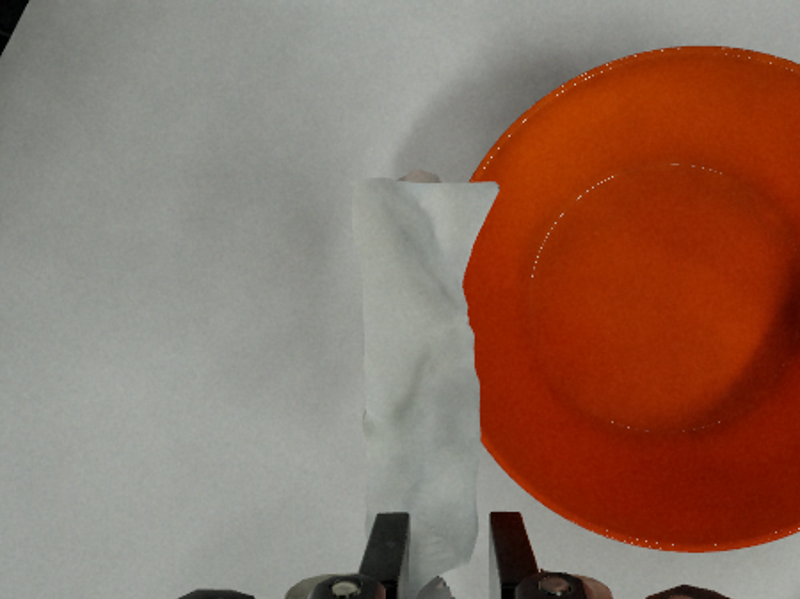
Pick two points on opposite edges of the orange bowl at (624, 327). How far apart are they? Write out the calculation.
Real size ~ 17.7 cm
Opposite edges: (683, 46), (742, 549)
Size in pixels = sqrt((742 - 683)**2 + (549 - 46)**2) = 506 px
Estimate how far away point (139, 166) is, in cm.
35.6
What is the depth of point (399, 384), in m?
0.171
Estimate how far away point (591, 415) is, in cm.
32.6
